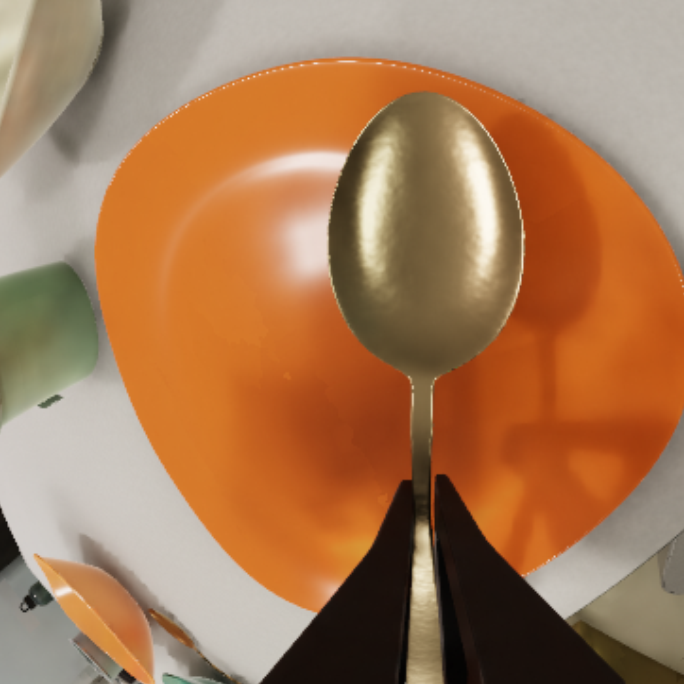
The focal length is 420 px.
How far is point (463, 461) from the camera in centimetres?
14.3

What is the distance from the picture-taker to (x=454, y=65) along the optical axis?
0.361 ft

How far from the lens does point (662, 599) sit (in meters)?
0.788

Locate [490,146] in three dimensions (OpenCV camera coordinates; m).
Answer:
(0.029, -0.042, 0.079)

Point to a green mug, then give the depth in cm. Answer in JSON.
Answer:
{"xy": [6, 359], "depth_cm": 17.1}

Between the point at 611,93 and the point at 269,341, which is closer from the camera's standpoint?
the point at 611,93

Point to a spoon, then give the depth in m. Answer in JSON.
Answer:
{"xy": [431, 178], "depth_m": 0.088}

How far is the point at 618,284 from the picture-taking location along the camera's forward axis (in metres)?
0.097

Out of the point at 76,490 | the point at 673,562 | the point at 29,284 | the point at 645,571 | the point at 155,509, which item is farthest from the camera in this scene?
the point at 645,571

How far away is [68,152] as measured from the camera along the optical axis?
20.5cm

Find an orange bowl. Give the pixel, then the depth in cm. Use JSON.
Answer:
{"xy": [91, 592], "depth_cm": 32.5}

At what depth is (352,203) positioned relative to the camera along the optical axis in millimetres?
93

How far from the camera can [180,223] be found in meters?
0.170

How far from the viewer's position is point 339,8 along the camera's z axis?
0.119 metres

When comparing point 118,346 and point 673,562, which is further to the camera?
point 673,562

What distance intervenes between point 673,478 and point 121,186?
24.7 cm

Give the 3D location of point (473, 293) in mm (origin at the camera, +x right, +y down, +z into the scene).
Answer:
(29, -11, 90)

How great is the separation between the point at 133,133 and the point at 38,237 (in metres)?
0.131

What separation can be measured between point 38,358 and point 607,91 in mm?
267

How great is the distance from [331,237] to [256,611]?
0.272 m
